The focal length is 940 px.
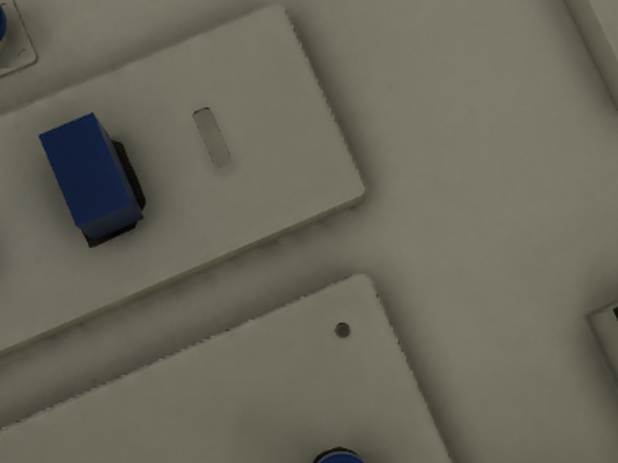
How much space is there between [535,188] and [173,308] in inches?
3.52

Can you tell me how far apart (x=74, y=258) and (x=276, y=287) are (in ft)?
0.15

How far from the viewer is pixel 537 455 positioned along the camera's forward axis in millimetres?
210

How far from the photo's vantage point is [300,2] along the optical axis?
0.750ft

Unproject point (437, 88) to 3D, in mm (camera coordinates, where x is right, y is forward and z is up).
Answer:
(31, 225, 34)

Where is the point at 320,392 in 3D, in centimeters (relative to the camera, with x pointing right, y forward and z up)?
(0.2, 20.4, -3.5)

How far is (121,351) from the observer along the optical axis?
0.705ft

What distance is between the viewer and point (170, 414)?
0.668 ft

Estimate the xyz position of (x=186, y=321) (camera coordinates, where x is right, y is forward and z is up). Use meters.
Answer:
(-0.028, 0.216, -0.021)

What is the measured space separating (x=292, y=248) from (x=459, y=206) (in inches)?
1.59

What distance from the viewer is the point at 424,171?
0.22m

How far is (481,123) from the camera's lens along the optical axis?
0.22 m

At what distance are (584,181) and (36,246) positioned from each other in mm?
127

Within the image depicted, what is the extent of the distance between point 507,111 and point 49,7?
11.2cm

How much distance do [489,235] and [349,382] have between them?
4.9 centimetres

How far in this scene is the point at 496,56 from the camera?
0.23 m

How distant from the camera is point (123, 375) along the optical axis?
206mm

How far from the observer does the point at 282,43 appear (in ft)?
0.71

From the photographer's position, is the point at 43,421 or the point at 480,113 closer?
the point at 43,421
